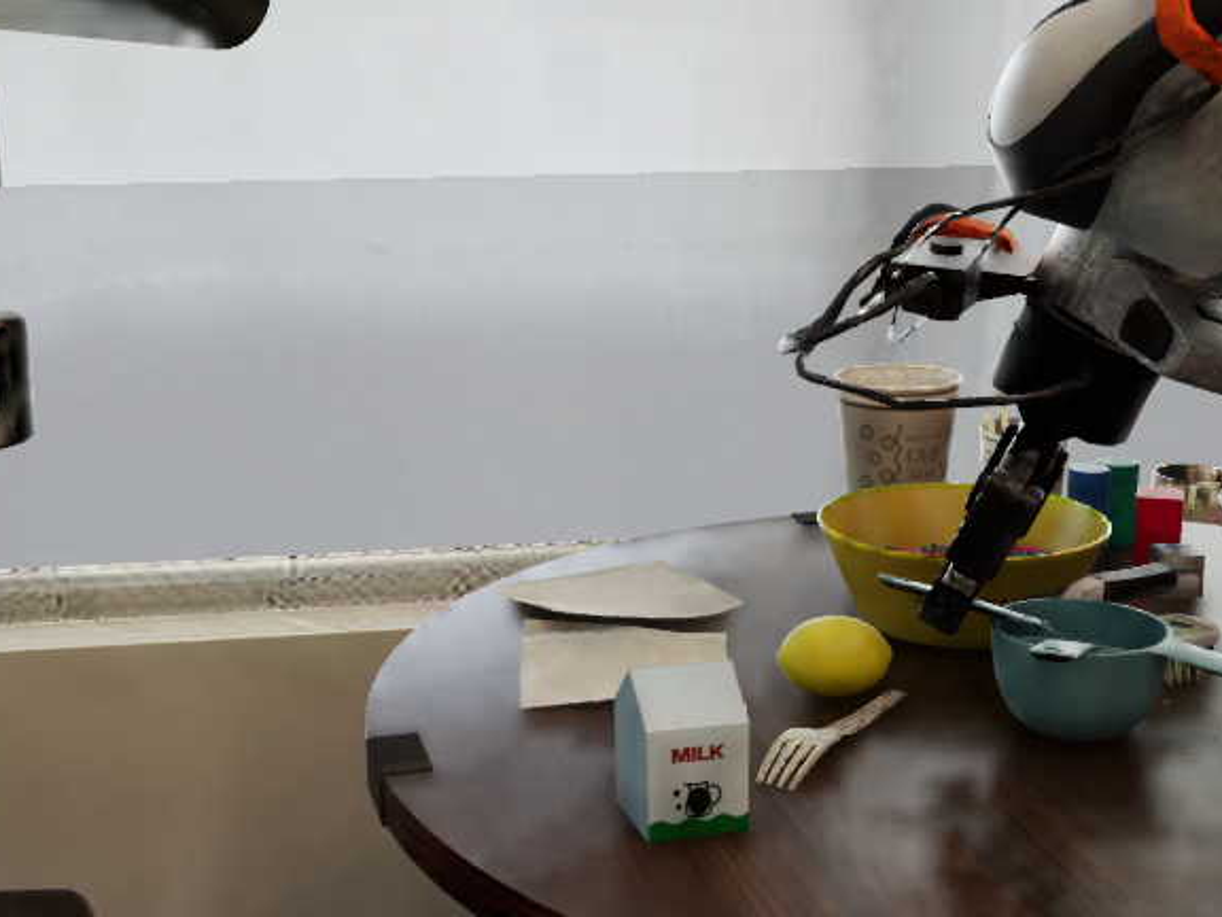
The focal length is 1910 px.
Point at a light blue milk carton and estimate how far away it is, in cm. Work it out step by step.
Position in the image: (675, 777)
Edge pixels: (682, 664), (682, 838)
Size in the image = 838 - 664 = 174 px
Actual size: about 8.0 cm
Depth = focal length * actual size / size in the image = 1910 * 8.0 / 174 = 87.8 cm
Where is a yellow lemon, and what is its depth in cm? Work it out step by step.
Position in the image: (866, 652)
Edge pixels: (776, 655), (893, 655)
Size in the image = 893 - 776 = 117 px
Actual size: about 6.4 cm
Depth = focal length * actual size / size in the image = 1910 * 6.4 / 117 = 104.5 cm
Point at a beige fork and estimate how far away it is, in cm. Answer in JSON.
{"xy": [817, 737], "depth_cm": 96.3}
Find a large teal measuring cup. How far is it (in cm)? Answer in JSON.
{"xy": [1070, 699], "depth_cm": 96.4}
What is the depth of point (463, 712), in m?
1.05
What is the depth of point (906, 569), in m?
1.10
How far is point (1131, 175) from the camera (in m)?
0.79
